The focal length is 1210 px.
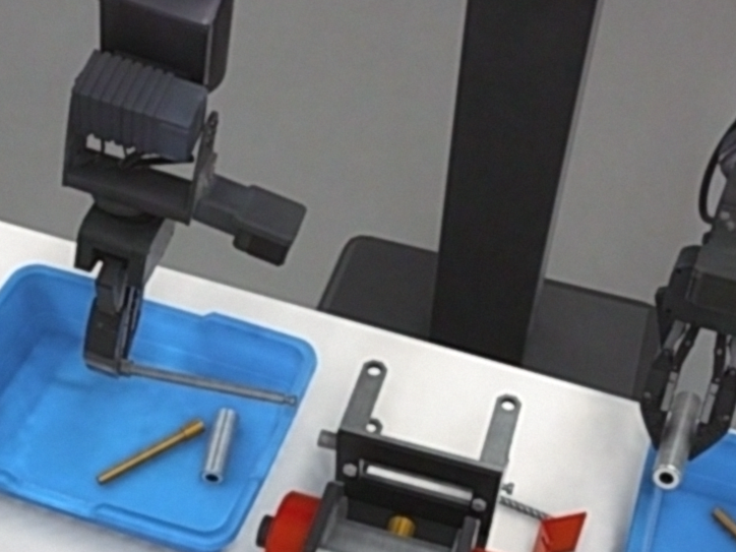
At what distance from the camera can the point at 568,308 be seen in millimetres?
2027

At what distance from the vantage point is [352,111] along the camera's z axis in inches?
105.14

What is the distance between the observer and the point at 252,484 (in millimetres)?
1039

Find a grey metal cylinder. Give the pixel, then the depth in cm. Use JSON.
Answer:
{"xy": [667, 479], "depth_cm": 98.0}

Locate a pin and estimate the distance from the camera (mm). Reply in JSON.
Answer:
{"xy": [172, 440], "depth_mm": 1143}

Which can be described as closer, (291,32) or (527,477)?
(527,477)

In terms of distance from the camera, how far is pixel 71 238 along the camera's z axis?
7.792 feet

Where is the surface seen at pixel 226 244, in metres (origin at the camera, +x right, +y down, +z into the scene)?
(-0.277, -0.061, 2.380)

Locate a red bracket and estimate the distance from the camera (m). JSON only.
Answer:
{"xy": [549, 535], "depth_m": 1.032}

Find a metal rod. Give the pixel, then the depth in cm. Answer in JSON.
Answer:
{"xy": [129, 368], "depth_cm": 101.4}

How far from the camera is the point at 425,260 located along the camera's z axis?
209.0 cm

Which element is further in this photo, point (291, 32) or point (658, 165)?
point (291, 32)

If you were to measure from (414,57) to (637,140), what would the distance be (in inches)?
21.67

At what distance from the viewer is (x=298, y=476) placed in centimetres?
113.9

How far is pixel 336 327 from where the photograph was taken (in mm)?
1266

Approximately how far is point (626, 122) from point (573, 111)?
4.083 feet

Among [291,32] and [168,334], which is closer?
[168,334]

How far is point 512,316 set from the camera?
5.787 feet

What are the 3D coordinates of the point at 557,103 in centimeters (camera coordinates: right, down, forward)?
(22.9, -20.9, 147.3)

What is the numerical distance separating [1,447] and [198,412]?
7.36 inches

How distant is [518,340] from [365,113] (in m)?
1.006
